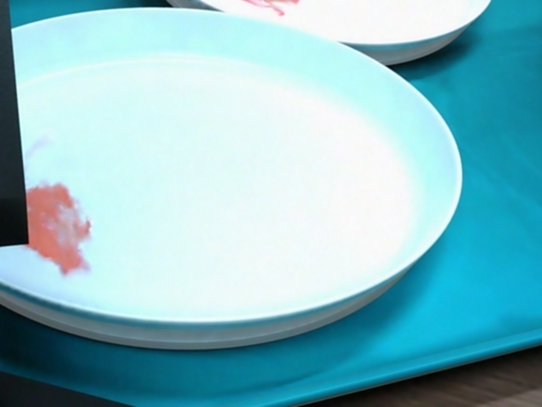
Q1. I'd like the distance from the camera to the point at (97,177). Report lengths in centimetres. Digits only.
A1. 29.6

Q2. I'd like the distance from the camera to the point at (10,189). Report lengths in centimetres. Digits only.
A2. 12.0

Q3. I'd like the distance from the camera to the point at (410,322). Report lengths in centimetres. Digits only.
A3. 26.7

Q4. I'd like the distance from the camera to the point at (87,242). Report lengths in centimetres. Digits only.
A4. 27.0

Q5. I'd like the distance from the camera to the point at (507,29). Report lengths in centimetres. Digits only.
A5. 45.5

Q6. I'd like the distance from the camera to the point at (284,3). Report lengths in centimetres. Digits only.
A6. 42.1

